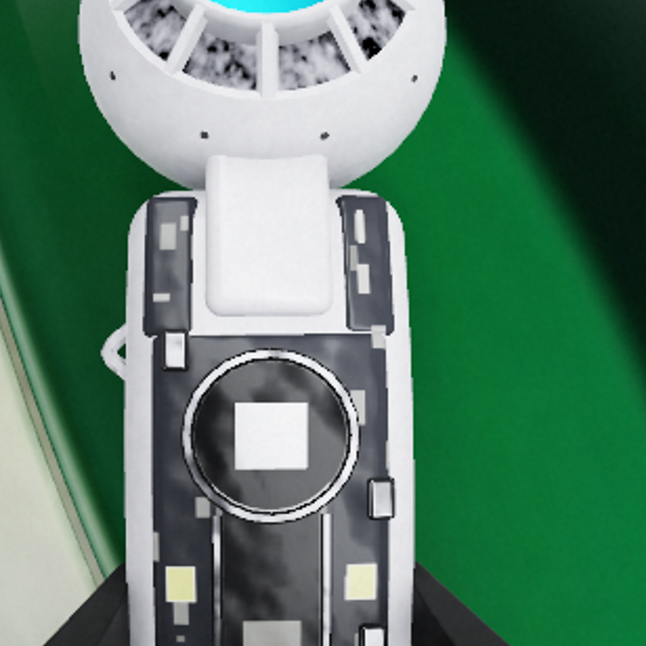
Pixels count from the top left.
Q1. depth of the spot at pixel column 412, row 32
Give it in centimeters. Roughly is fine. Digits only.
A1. 9

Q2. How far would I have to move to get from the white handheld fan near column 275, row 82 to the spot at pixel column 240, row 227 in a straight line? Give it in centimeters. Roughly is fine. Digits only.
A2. 2

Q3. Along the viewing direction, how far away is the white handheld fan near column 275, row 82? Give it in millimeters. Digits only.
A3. 86

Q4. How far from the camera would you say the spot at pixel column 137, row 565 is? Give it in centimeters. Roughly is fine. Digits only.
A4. 9

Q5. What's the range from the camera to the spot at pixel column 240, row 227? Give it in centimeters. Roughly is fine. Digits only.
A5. 9

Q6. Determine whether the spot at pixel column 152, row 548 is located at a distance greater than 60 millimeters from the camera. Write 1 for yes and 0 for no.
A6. 1

